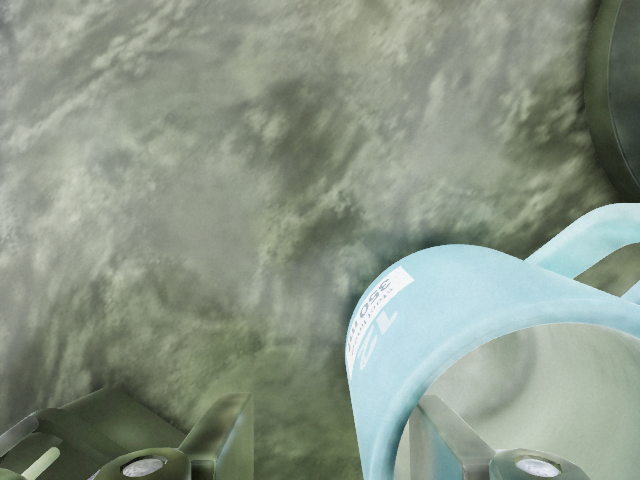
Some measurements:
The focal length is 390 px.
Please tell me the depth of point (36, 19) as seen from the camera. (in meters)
Close to 0.156 meters.
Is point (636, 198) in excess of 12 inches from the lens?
No
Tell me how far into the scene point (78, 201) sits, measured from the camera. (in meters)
About 0.164 meters.
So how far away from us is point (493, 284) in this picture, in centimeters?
Close to 9.2 centimeters.
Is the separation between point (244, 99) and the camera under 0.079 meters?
No
